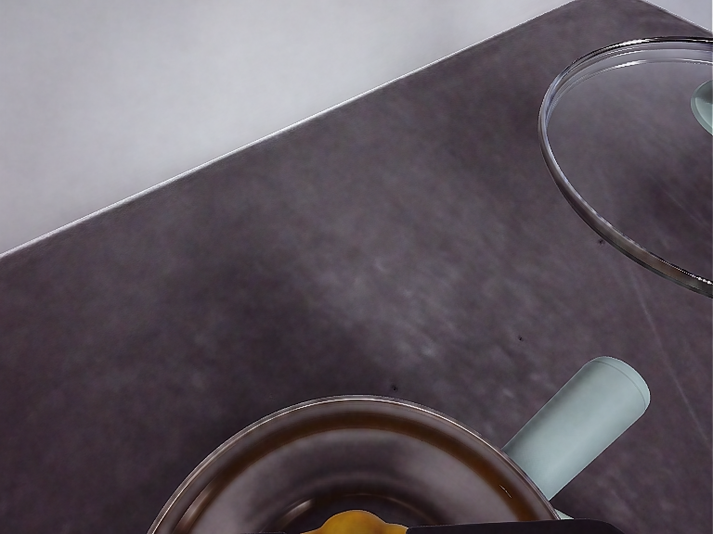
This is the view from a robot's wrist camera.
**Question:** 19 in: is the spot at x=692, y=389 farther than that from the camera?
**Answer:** no

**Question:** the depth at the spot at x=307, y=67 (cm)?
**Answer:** 49.2 cm

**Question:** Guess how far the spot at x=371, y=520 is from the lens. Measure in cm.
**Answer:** 16.8 cm

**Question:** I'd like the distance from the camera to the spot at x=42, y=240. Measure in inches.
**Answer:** 17.3 in

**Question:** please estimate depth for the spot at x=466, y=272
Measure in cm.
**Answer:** 41.4 cm

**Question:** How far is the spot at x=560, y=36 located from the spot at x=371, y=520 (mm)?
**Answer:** 630 mm

